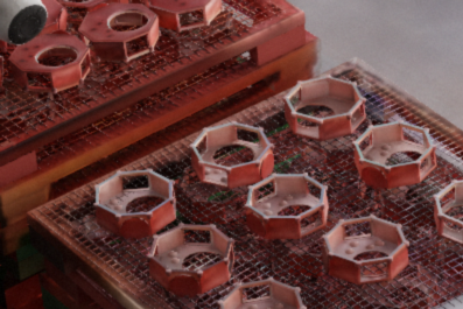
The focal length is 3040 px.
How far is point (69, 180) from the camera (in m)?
4.678
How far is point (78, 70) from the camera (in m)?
4.659
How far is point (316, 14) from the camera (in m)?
6.351
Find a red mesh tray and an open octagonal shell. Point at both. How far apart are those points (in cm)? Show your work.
Red mesh tray: pixel (272, 25), depth ≈ 479.0 cm
Open octagonal shell: pixel (162, 271), depth ≈ 432.8 cm
Difference across the image ≈ 41.0 cm
Depth difference = 479.0 - 432.8 = 46.2 cm
Distance = √(difference across the image² + depth difference²) = √(41.0² + 46.2²) = 61.8 cm
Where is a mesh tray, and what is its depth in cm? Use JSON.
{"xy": [54, 224], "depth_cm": 448.0}
